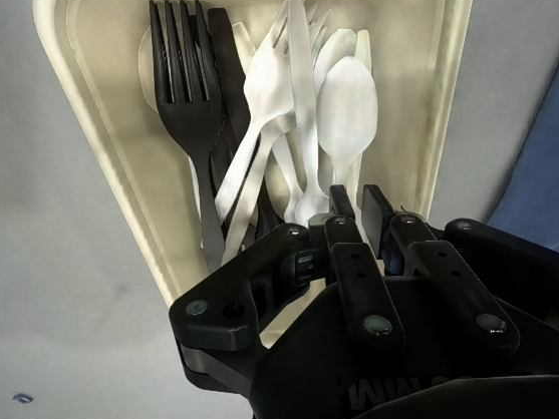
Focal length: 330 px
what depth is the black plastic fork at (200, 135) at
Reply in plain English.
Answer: The black plastic fork at (200, 135) sits about 16.5 centimeters away.
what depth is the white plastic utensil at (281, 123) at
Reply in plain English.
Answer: The white plastic utensil at (281, 123) sits about 17.8 centimeters away.
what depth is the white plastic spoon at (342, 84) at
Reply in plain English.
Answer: The white plastic spoon at (342, 84) sits about 16.5 centimeters away.
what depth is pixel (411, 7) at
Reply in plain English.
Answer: Pixel (411, 7) sits about 13.7 centimeters away.
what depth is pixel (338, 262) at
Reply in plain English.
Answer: Pixel (338, 262) sits about 9.5 centimeters away.
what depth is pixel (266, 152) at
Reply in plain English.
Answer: Pixel (266, 152) sits about 18.4 centimeters away.
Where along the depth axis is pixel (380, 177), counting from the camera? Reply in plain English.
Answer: It's roughly 19.0 centimeters from the lens.
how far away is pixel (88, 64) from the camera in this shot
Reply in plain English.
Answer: Its depth is about 13.7 centimeters.
